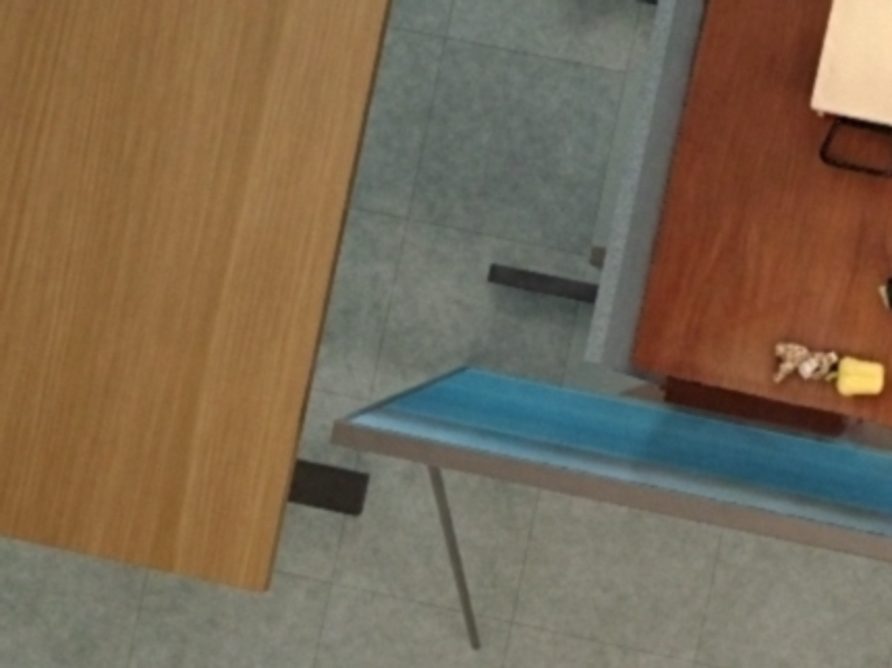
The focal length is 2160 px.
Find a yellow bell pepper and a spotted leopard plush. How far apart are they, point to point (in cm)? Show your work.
Yellow bell pepper: at (870, 376), depth ≈ 266.2 cm
Spotted leopard plush: at (793, 359), depth ≈ 268.3 cm
Difference in the image plane ≈ 9.6 cm
Depth difference = 268.3 - 266.2 = 2.1 cm
Total distance = √(difference in the image plane² + depth difference²) = √(9.6² + 2.1²) = 9.8 cm
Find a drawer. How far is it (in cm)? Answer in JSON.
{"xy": [857, 123], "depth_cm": 266.3}
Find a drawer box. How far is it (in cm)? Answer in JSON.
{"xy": [890, 61], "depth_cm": 260.8}
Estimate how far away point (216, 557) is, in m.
2.749
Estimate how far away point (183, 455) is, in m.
2.757
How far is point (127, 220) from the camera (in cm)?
277.2
